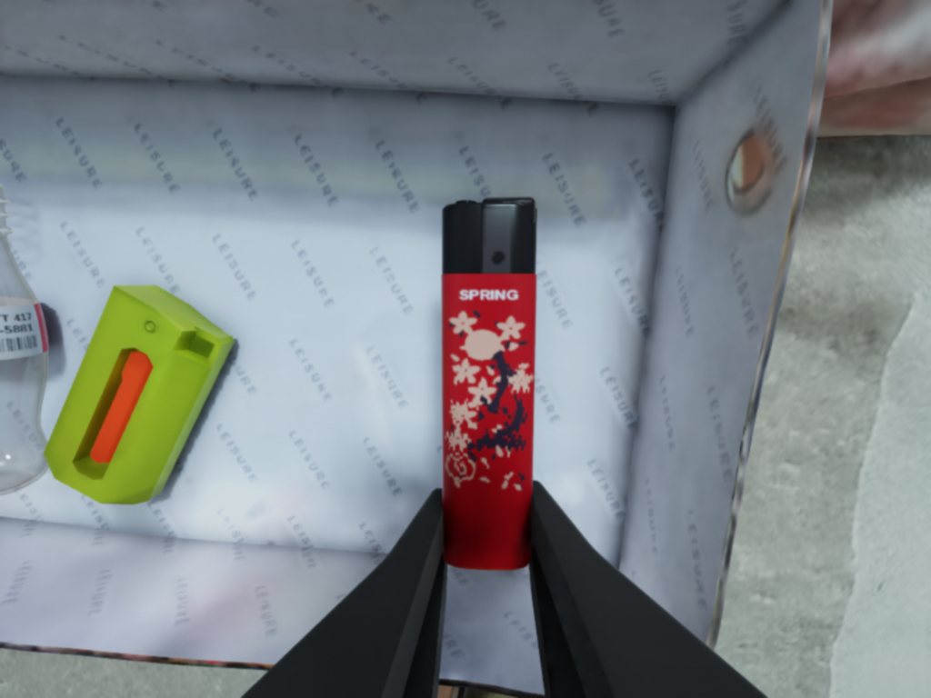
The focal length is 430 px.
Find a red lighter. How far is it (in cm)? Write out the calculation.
Pixel: (486, 257)
Edge pixels: (486, 569), (489, 197)
Apparent size = √((489 - 486)² + (569 - 197)²) = 372 px
Actual size ≈ 8.1 cm
Distance = focal length · actual size / apparent size = 430 · 8.1 / 372 = 9.4 cm
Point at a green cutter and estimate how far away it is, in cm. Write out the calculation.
Pixel: (121, 427)
Edge pixels: (86, 495), (180, 300)
Apparent size = √((180 - 86)² + (495 - 300)²) = 216 px
Actual size ≈ 7.3 cm
Distance = focal length · actual size / apparent size = 430 · 7.3 / 216 = 14.5 cm
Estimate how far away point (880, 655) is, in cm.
16.4
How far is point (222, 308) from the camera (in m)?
0.150
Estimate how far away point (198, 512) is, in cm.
16.4
